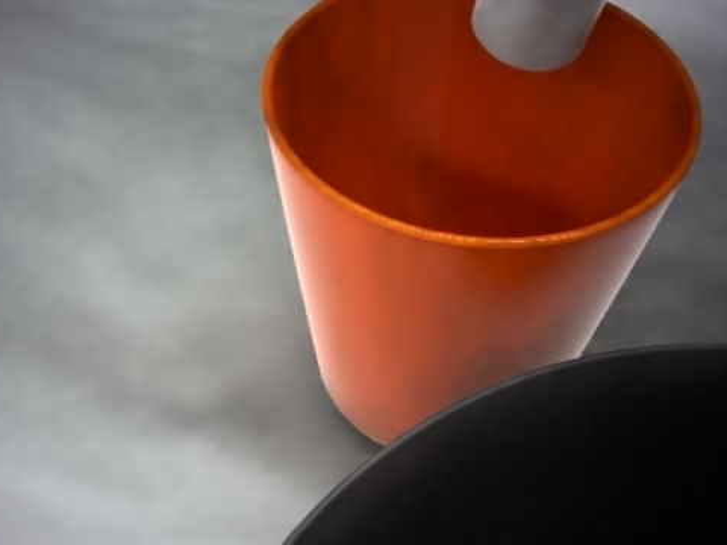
Along the viewing direction, how far away is the surface at 170,323? Answer: 9.2 inches.
Along the viewing direction, how far away is the surface at 35,306? Answer: 9.2 inches.
Along the viewing direction, how far away is the surface at 383,112? Answer: 8.1 inches.
Along the viewing direction, how far away is the surface at 544,529? Answer: 6.6 inches.
Along the viewing direction, how far away is the surface at 209,262? Answer: 9.7 inches.
Along the viewing direction, how far away is the surface at 164,68? Answer: 11.9 inches.
How far from the camera would you say the surface at 592,6 is? Answer: 5.2 inches.
Tell me the distance between the surface at 170,323 and the surface at 209,262. Answer: 0.9 inches.
